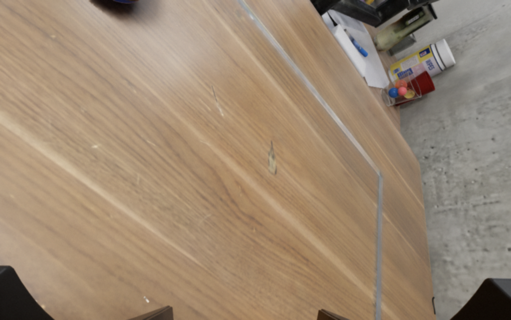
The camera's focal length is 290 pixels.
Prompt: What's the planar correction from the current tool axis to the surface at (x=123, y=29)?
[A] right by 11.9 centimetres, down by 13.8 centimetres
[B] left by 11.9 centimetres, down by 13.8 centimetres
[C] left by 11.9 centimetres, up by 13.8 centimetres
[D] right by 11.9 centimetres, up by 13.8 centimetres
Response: C

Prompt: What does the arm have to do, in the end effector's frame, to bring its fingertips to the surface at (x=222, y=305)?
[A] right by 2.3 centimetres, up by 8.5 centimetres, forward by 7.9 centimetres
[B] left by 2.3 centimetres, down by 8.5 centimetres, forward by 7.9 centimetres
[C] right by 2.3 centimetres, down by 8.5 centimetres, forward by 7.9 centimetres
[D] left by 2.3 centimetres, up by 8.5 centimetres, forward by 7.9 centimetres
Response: B

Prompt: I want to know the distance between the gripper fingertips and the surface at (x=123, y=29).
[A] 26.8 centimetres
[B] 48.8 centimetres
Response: A

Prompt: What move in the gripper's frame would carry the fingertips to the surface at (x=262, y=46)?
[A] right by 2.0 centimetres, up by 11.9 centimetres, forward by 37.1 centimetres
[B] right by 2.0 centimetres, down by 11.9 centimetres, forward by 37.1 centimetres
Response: A

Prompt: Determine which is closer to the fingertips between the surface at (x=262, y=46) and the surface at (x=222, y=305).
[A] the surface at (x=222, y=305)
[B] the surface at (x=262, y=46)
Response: A

